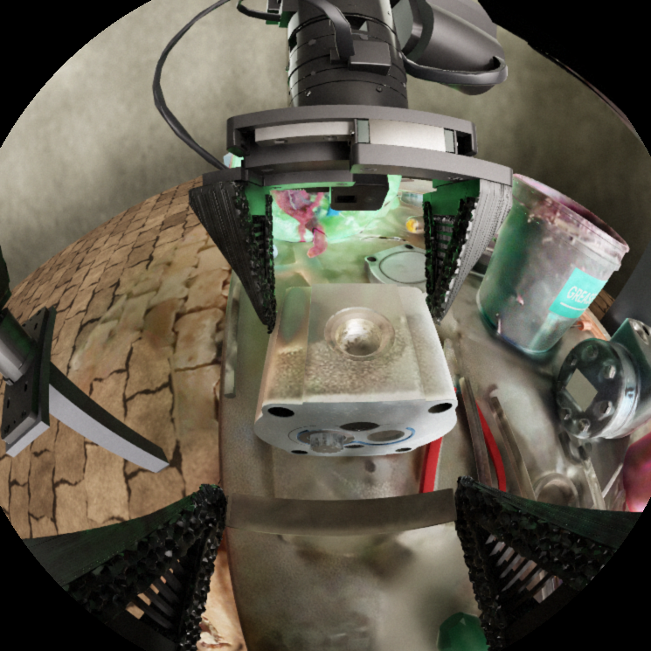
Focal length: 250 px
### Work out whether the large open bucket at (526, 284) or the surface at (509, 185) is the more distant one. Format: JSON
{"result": "large open bucket at (526, 284)"}

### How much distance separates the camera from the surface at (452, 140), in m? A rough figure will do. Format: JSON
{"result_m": 0.07}

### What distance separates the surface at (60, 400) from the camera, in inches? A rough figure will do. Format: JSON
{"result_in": 7}

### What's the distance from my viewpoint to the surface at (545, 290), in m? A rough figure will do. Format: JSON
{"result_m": 0.15}

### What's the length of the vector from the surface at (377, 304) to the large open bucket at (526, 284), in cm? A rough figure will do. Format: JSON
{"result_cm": 15}

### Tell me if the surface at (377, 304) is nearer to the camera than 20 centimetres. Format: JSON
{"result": true}

